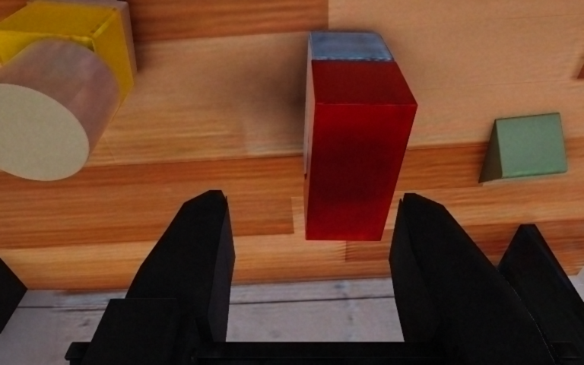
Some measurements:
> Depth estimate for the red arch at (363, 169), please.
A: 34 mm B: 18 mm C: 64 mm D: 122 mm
D
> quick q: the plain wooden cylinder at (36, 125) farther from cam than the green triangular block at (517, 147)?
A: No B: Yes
A
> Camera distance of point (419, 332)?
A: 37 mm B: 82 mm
B
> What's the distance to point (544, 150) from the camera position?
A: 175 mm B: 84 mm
A
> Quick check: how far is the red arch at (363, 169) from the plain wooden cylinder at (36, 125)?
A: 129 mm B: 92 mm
B
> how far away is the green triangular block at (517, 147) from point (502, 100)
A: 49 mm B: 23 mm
B
